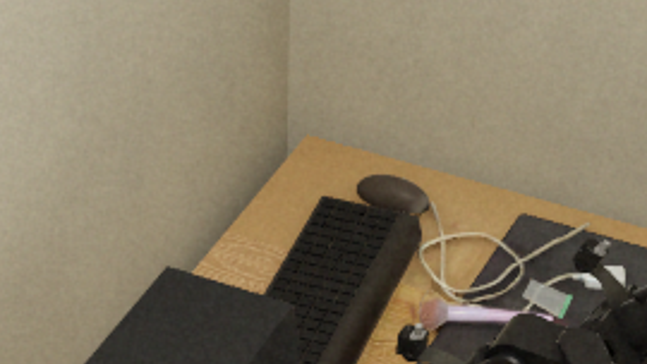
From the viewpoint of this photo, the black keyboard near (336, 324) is 303 cm away.
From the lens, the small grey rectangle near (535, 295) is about 310 cm away.
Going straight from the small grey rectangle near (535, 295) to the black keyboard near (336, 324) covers 24 cm.
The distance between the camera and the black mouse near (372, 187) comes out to 324 cm.
